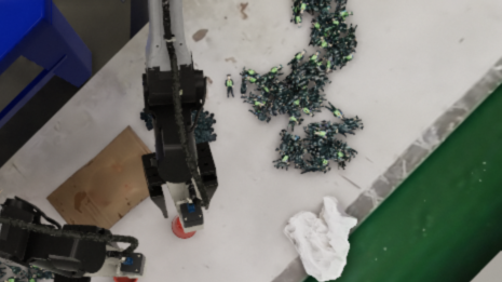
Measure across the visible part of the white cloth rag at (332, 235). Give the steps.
Physical span: about 10.0 cm
Edges: (300, 256), (357, 220)
Apparent span = sqrt((357 - 300)^2 + (256 - 220)^2) = 67 px
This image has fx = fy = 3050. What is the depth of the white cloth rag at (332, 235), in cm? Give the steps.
Depth = focal length * physical span / apparent span = 3050 * 10.0 / 67 = 455.2 cm
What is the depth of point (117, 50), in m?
5.342
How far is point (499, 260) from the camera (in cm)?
336.5
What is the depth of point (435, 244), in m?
4.556
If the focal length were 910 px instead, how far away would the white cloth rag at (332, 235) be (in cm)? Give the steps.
Depth = focal length * physical span / apparent span = 910 * 10.0 / 67 = 135.8 cm
